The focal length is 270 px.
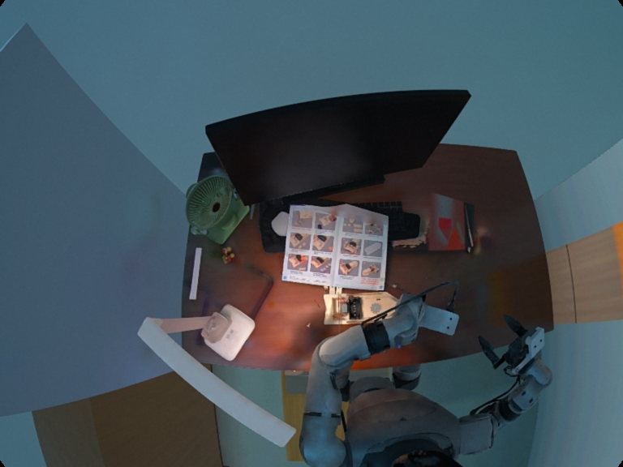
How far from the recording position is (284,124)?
41.9cm

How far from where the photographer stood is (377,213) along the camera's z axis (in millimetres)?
738

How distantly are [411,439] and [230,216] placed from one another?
2.363ft

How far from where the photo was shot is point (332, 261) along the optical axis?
0.716 metres

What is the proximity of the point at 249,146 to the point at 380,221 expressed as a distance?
17.27 inches

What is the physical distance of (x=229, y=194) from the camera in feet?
2.426

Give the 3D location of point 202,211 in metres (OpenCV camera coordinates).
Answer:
(-0.290, -0.059, 0.665)

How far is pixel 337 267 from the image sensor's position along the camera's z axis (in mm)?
715

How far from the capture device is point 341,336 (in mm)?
454

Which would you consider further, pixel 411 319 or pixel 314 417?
pixel 411 319

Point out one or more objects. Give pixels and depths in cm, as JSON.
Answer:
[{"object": "instruction sheet", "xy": [330, 250], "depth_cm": 71.7}, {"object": "pale wooden boat model", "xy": [360, 302], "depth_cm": 68.8}, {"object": "green desk fan", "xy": [209, 208], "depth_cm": 67.6}, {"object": "computer mouse", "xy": [280, 227], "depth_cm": 72.7}, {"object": "black monitor", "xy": [337, 133], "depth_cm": 48.0}, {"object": "white strip", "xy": [195, 275], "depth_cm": 73.2}]

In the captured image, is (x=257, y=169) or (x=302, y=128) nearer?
(x=302, y=128)

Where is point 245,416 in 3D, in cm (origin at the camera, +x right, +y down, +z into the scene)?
(-10.2, 28.2, 33.4)

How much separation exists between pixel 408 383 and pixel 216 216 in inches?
30.23

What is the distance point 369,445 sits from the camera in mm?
321

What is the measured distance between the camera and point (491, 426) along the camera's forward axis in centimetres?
34.7

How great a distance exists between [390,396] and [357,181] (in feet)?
1.928

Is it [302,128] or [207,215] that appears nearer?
[302,128]
